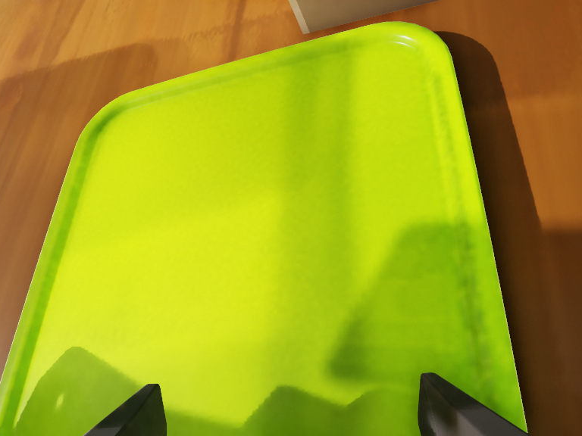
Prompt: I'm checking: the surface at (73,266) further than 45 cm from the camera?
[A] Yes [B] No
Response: B

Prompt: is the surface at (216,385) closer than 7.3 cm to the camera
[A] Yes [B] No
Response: B

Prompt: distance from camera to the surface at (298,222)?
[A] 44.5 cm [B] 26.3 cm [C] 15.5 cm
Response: C

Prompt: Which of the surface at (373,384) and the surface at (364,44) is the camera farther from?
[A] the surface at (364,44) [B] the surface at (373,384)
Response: A

